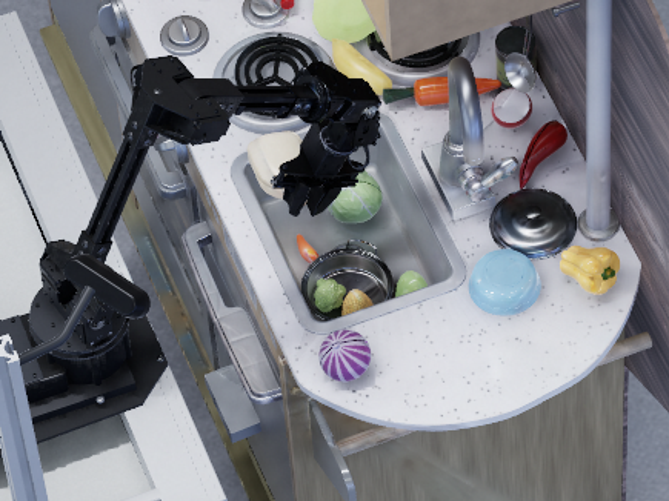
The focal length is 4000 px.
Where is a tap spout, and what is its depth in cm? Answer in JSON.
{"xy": [460, 106], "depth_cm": 412.3}
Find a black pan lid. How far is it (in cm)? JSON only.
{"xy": [539, 237], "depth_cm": 429.0}
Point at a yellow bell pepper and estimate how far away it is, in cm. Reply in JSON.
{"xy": [597, 280], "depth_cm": 423.0}
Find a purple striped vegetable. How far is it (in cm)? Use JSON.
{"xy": [340, 357], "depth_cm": 416.9}
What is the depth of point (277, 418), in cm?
447.4
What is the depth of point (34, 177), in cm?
431.6
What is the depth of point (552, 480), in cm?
464.9
